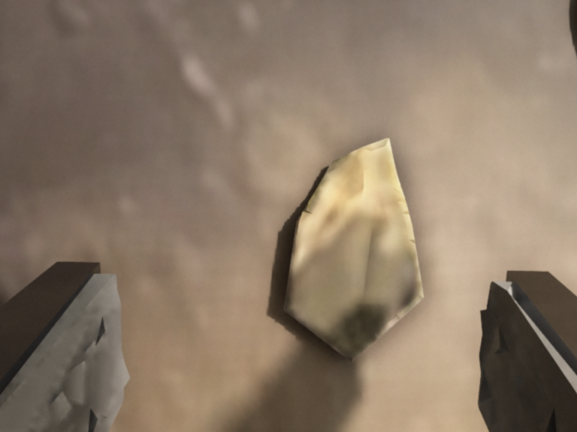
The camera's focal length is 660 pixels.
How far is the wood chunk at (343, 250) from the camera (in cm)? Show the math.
Real span ≈ 2.9 cm
Endpoints: (323, 176), (369, 346)
Apparent span = √((369 − 323)² + (346 − 176)²) = 176 px
Distance from the camera = focal length × real span / apparent span = 660 × 2.9 / 176 = 10.9 cm
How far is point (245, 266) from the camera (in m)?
0.11
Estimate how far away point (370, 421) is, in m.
0.11
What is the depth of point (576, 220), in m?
0.12
